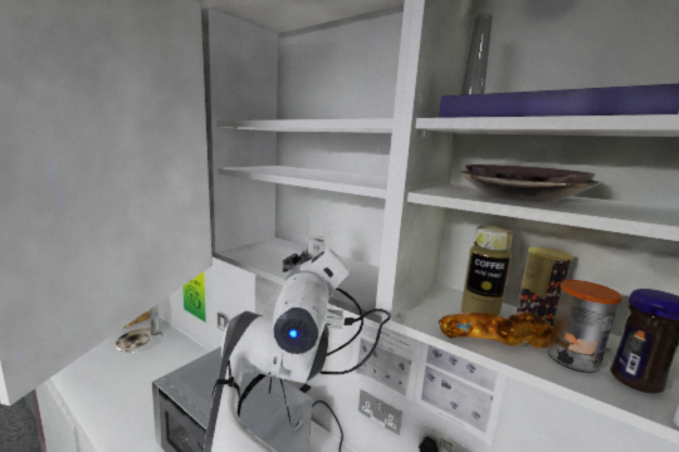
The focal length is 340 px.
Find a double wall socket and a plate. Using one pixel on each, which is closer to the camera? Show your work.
Double wall socket: pixel (379, 409), depth: about 107.7 cm
Plate: pixel (533, 192), depth: about 55.8 cm
Comparison: 55.8 < 107.7
Closer: plate
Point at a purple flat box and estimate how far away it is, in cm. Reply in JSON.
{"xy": [595, 101], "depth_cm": 46.4}
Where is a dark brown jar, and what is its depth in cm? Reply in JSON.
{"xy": [655, 345], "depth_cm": 49.4}
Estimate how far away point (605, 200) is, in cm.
63.9
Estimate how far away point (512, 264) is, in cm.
76.8
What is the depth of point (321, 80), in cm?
102.1
